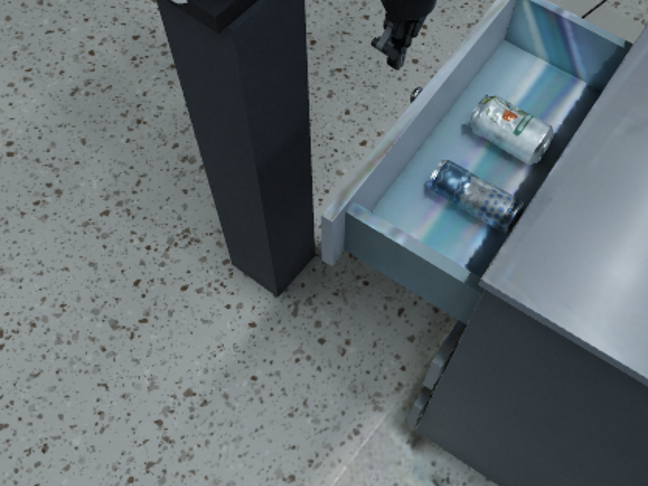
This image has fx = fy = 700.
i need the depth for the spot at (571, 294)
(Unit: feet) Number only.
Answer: 2.4
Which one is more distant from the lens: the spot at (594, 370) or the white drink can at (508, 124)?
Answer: white drink can at (508, 124)
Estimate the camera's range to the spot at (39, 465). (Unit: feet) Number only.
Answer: 4.9
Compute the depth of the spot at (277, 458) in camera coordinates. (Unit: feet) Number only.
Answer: 4.8
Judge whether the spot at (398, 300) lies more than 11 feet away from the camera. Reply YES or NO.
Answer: NO
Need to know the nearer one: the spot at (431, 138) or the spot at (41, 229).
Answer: spot at (431, 138)
